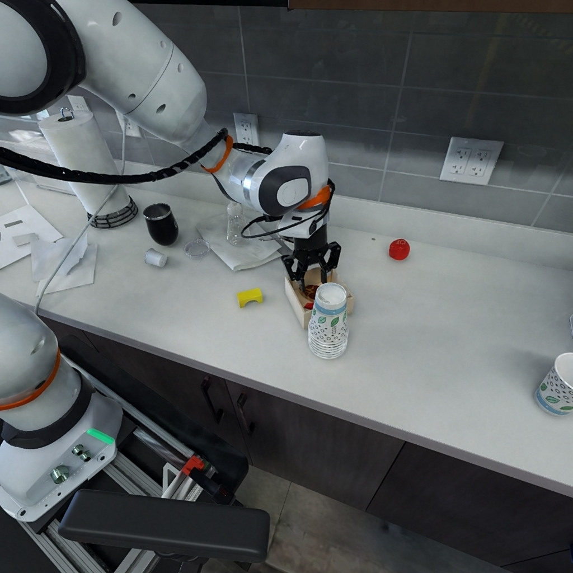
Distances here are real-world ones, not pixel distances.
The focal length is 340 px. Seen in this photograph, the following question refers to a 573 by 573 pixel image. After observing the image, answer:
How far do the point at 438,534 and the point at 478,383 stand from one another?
0.694 metres

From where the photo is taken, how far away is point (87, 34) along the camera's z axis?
351 millimetres

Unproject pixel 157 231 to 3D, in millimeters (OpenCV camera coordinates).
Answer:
(-382, -162, 1020)

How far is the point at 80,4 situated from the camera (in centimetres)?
34.2

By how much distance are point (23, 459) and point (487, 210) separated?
1142 millimetres

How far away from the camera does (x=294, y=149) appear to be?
0.598 meters

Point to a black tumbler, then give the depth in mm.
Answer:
(157, 227), 1011 mm

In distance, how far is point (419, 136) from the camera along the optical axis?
0.858 m

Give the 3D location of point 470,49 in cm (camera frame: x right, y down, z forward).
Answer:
(37.9, -48.8, 71.0)

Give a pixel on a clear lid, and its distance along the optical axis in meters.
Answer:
[193, 249], 1.063 meters

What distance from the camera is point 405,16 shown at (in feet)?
2.328

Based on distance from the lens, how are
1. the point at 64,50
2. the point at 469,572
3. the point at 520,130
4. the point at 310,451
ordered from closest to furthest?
1. the point at 64,50
2. the point at 520,130
3. the point at 310,451
4. the point at 469,572

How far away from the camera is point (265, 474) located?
1.404 m

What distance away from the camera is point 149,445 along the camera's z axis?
65.8cm

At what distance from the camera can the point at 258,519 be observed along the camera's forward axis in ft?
0.945

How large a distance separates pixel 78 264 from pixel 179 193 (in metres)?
0.431

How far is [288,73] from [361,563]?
1.558m

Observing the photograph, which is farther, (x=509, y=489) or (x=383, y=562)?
(x=383, y=562)

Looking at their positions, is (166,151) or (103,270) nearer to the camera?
(103,270)
